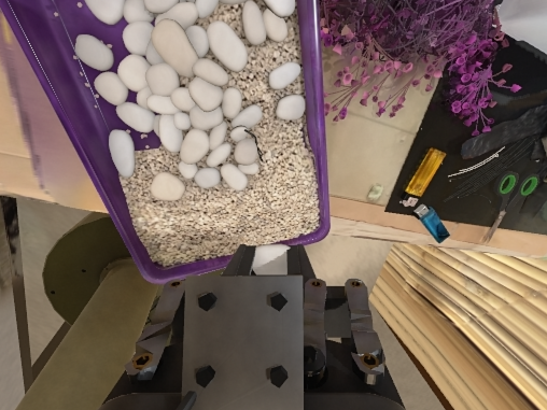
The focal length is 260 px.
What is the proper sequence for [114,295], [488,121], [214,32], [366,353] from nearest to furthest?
[366,353], [214,32], [488,121], [114,295]

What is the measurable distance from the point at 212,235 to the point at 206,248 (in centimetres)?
2.0

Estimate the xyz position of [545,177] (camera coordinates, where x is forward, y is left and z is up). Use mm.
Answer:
(385, -422, 40)

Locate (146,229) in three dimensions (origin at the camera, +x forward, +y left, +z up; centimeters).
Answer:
(29.8, 14.3, -3.1)

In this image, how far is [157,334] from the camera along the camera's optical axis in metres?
0.096

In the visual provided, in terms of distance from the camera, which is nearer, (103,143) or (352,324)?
(352,324)

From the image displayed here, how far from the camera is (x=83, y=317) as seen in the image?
618mm

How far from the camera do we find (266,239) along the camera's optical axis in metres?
0.327

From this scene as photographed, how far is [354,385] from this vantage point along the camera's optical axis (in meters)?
0.075

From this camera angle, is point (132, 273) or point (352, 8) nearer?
point (352, 8)

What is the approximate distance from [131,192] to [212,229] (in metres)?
0.095

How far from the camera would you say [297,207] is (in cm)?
31.1

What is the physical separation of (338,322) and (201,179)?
0.681ft

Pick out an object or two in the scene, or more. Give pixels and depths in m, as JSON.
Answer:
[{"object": "pebble", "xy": [228, 44], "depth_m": 0.240}]

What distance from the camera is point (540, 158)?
373mm

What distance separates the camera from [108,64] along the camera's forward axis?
0.829 ft

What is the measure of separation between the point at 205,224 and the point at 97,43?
19.0 cm

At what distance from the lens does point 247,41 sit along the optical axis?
253mm
